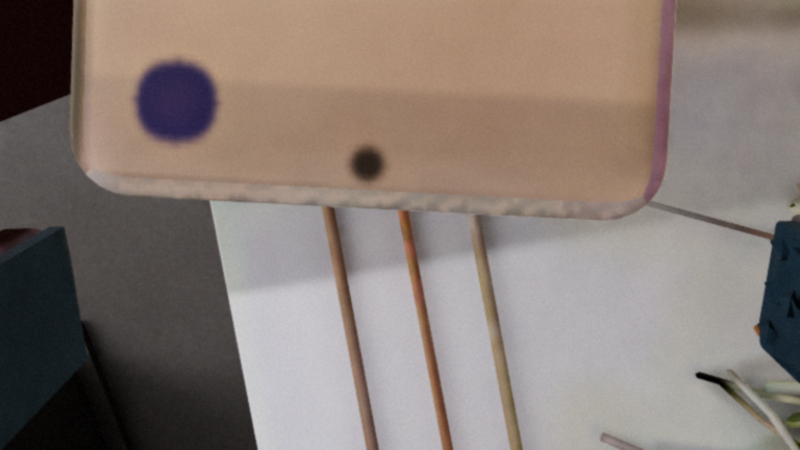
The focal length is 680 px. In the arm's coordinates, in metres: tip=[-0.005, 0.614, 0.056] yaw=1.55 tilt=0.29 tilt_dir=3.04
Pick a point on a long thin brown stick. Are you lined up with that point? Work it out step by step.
Long thin brown stick: at (414, 261)
Where the gripper would land: (407, 255)
Offset right in the image ≈ 0.002 m
Offset up in the image ≈ -0.002 m
Image right, in the arm's axes = (cos(yaw), sin(yaw)) = (cos(1.55), sin(1.55)) = (0.021, 1.000)
Image up, in the arm's axes = (-sin(yaw), cos(yaw)) = (-1.000, 0.021)
Move = offset right * image right + offset up * image up = 0.002 * (0.021, 1.000) + (-0.002) * (-1.000, 0.021) = (0.002, 0.002) m
New position = tip + move = (-0.005, 0.614) + (0.002, 0.002) = (-0.003, 0.616) m
Length of the move = sqrt(0.002^2 + 0.002^2) = 0.003 m
Lined up (within 0.02 m)? 0.003 < 0.02, so yes
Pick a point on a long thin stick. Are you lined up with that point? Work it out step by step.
Long thin stick: at (500, 370)
Where the gripper would land: (407, 255)
Offset right in the image ≈ 0.025 m
Offset up in the image ≈ -0.031 m
Image right, in the arm's axes = (cos(yaw), sin(yaw)) = (cos(1.55), sin(1.55)) = (0.021, 1.000)
Image up, in the arm's axes = (-sin(yaw), cos(yaw)) = (-1.000, 0.021)
Move = offset right * image right + offset up * image up = 0.025 * (0.021, 1.000) + (-0.031) * (-1.000, 0.021) = (0.032, 0.024) m
New position = tip + move = (-0.005, 0.614) + (0.032, 0.024) = (0.027, 0.638) m
Length of the move = sqrt(0.032^2 + 0.024^2) = 0.040 m
Lined up (within 0.02 m)? 0.040 >= 0.02, so no
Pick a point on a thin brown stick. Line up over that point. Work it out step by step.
Thin brown stick: at (346, 310)
Where the gripper would land: (407, 255)
Offset right in the image ≈ -0.017 m
Offset up in the image ≈ -0.014 m
Image right, in the arm's axes = (cos(yaw), sin(yaw)) = (cos(1.55), sin(1.55)) = (0.021, 1.000)
Image up, in the arm's axes = (-sin(yaw), cos(yaw)) = (-1.000, 0.021)
Move = offset right * image right + offset up * image up = -0.017 * (0.021, 1.000) + (-0.014) * (-1.000, 0.021) = (0.014, -0.017) m
New position = tip + move = (-0.005, 0.614) + (0.014, -0.017) = (0.009, 0.597) m
Length of the move = sqrt(0.014^2 + (-0.017)^2) = 0.022 m
Already lined up (within 0.02 m)? 0.022 >= 0.02, so no
